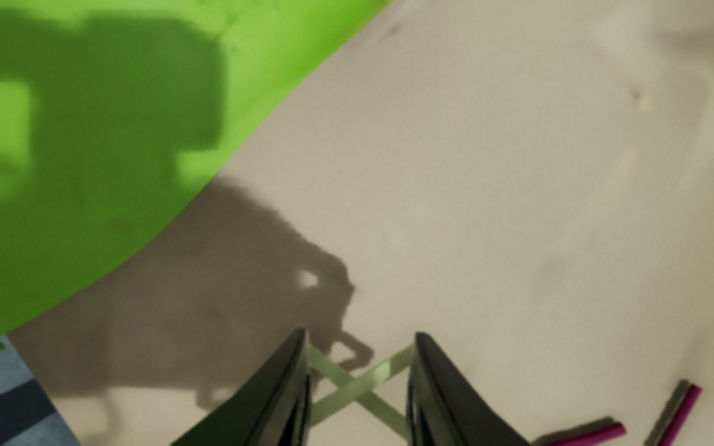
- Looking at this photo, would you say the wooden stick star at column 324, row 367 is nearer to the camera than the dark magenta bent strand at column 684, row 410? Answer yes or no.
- Yes.
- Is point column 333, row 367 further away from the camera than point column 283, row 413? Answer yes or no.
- Yes.
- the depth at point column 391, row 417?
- Approximately 9.4 cm.
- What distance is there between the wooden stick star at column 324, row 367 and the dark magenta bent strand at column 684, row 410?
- Approximately 14.3 cm.
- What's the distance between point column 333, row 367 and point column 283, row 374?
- Approximately 3.1 cm.
